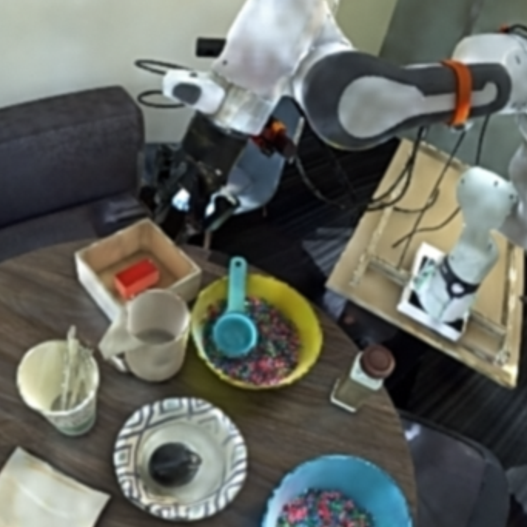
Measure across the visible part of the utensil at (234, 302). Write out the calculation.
Physical size ≈ 13.9 cm
Edge pixels: (234, 257), (234, 357)
Size in the image = 357 - 257 = 100 px
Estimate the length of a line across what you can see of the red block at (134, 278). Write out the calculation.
Physical size ≈ 6.6 cm
Edge pixels: (117, 288), (156, 268)
Size in the image = √((156 - 117)² + (288 - 268)²) = 44 px
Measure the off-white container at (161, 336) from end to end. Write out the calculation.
Physical size ≈ 9.6 cm
Edge pixels: (118, 312), (183, 355)
Size in the image = √((183 - 118)² + (355 - 312)²) = 78 px
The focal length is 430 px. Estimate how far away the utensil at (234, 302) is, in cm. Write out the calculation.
Depth = focal length · physical size / size in the image = 430 · 13.9 / 100 = 59.8 cm
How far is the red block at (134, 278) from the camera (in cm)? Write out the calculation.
Depth = focal length · physical size / size in the image = 430 · 6.6 / 44 = 64.5 cm
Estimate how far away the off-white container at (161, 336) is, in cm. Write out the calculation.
Depth = focal length · physical size / size in the image = 430 · 9.6 / 78 = 52.9 cm
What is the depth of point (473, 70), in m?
0.37
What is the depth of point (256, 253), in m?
2.15
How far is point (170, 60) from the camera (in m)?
1.74
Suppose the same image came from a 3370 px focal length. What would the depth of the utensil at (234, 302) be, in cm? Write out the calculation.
Depth = focal length · physical size / size in the image = 3370 · 13.9 / 100 = 468.4 cm
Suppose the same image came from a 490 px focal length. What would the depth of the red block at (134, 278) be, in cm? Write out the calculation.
Depth = focal length · physical size / size in the image = 490 · 6.6 / 44 = 73.5 cm
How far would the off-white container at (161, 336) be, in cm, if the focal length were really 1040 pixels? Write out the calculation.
Depth = focal length · physical size / size in the image = 1040 · 9.6 / 78 = 128.0 cm
